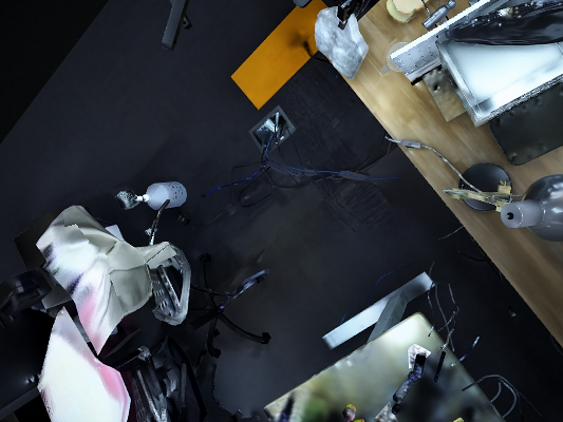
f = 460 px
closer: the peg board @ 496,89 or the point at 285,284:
peg board @ 496,89
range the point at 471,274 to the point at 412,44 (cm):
143
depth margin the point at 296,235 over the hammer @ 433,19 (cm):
140
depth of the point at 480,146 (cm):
145
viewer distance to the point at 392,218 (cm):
231
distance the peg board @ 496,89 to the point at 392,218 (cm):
128
